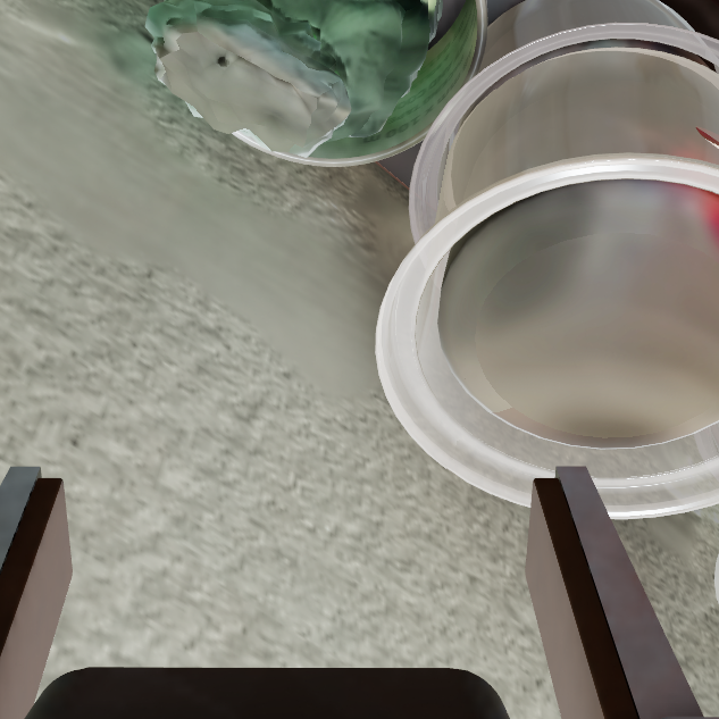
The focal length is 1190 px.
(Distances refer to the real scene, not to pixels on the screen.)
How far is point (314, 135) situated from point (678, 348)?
0.102 meters

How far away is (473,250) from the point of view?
276 millimetres

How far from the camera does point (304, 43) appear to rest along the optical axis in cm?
29.5

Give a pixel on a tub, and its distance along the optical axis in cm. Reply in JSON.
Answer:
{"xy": [566, 228], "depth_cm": 26.5}

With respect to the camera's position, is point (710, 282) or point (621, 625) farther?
point (710, 282)

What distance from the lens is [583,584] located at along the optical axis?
13.0 centimetres

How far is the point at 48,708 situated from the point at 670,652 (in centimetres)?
8.0

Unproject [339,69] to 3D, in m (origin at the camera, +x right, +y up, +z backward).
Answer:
(-0.005, 0.075, -0.304)

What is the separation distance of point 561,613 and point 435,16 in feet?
0.720

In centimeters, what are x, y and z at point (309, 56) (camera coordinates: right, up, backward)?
(-1.2, 7.6, -29.5)

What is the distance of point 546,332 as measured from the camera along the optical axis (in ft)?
0.933

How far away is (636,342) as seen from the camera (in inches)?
11.17

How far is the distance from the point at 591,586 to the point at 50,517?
62 mm

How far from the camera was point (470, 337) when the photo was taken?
0.948 feet

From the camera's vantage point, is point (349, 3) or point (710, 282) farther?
point (349, 3)

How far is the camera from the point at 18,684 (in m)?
0.126

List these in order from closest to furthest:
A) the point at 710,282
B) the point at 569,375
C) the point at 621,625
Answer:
the point at 621,625, the point at 710,282, the point at 569,375

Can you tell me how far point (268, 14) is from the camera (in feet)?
0.952
